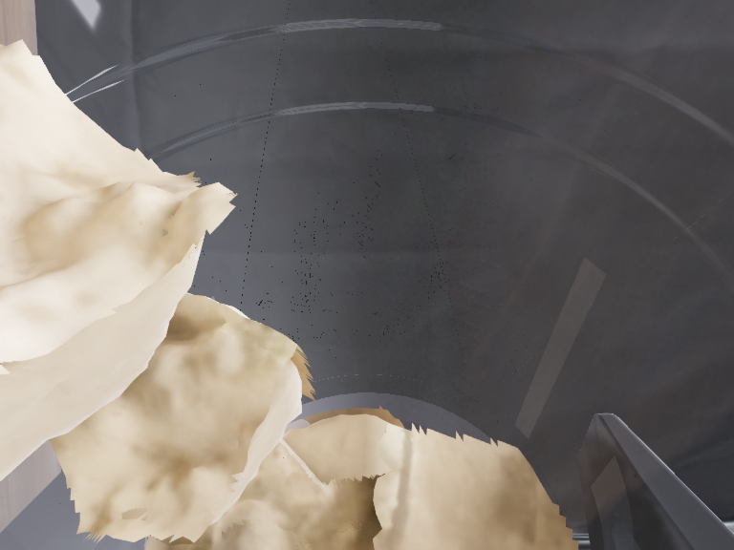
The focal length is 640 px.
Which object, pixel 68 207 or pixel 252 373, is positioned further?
pixel 252 373

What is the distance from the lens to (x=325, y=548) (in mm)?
100

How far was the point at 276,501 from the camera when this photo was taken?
0.335 ft

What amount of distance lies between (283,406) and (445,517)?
39mm

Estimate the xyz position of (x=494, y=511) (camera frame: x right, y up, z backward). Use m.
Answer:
(0.020, -0.037, -0.100)

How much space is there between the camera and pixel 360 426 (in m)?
0.134

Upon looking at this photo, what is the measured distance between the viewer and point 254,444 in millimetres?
71

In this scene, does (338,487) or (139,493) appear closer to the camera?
(139,493)

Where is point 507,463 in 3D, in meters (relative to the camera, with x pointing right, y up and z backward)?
(0.023, -0.031, -0.105)

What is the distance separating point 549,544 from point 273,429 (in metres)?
0.054

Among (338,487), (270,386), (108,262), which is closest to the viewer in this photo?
(108,262)

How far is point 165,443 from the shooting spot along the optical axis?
69 millimetres

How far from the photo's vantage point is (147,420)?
2.63 inches

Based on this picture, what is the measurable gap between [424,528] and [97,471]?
4.9cm

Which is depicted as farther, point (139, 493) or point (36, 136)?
point (139, 493)

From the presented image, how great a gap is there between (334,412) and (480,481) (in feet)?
0.146

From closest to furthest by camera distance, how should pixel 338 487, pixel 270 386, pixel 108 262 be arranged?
pixel 108 262 → pixel 270 386 → pixel 338 487

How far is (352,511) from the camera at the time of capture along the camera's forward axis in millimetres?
103

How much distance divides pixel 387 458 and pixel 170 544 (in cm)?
3.9

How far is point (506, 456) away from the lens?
0.106m

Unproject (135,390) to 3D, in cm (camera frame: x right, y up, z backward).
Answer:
(-2.4, -1.2, -6.6)

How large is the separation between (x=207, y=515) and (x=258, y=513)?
2.9cm

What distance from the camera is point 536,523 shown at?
10.2 cm
